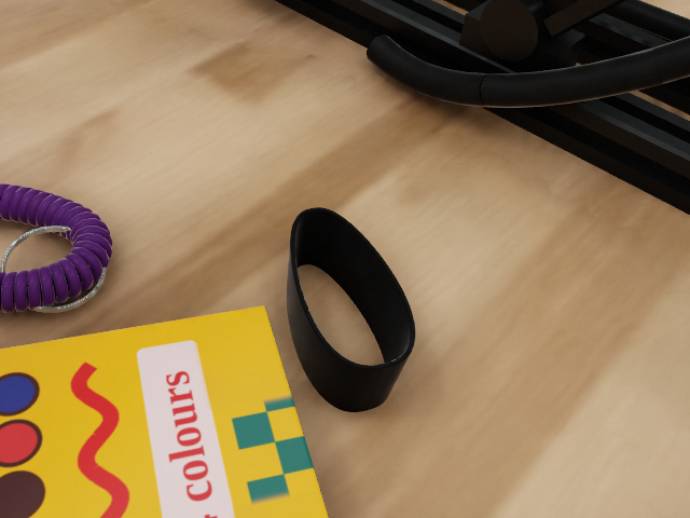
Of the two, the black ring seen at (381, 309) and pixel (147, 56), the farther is pixel (147, 56).
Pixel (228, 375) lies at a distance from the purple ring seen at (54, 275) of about 2.6 inches.
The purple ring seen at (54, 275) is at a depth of 8.3 inches.
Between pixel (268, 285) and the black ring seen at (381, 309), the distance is 1.4 inches.
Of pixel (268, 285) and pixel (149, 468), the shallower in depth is pixel (149, 468).
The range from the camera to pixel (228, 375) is 6.8 inches.
